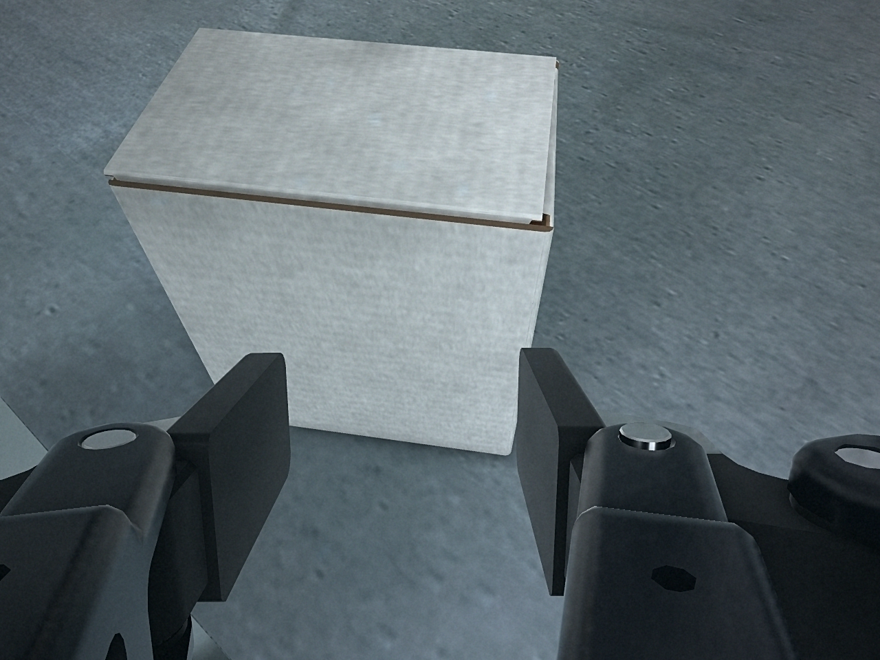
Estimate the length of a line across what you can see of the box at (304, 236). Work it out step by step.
True span ≈ 13.3 cm
Edge pixels: (129, 222), (548, 257)
Span in pixels = √((548 - 129)² + (257 - 222)²) = 420 px
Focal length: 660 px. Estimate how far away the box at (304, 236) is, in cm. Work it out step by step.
Distance = focal length × true span / span in pixels = 660 × 13.3 / 420 = 20.9 cm
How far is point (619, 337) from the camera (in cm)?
34.5
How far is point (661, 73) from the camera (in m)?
0.49
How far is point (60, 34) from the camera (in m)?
0.52
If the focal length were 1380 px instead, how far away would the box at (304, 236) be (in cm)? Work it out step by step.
Distance = focal length × true span / span in pixels = 1380 × 13.3 / 420 = 43.7 cm
